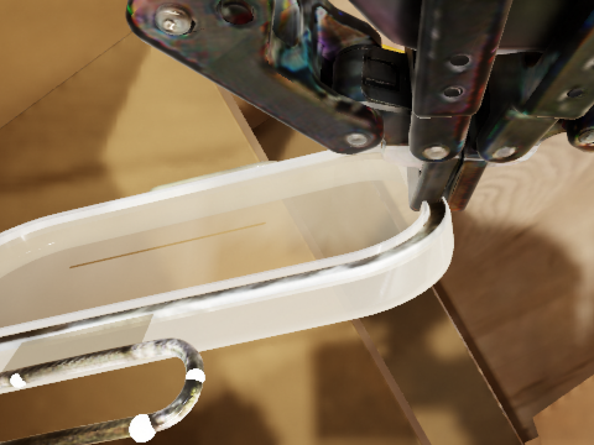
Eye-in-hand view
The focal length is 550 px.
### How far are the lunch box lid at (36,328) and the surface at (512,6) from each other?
About 13.4 centimeters.

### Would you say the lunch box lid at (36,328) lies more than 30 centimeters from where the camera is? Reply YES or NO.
NO

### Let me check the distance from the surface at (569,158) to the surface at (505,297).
The distance is about 18.0 centimeters.

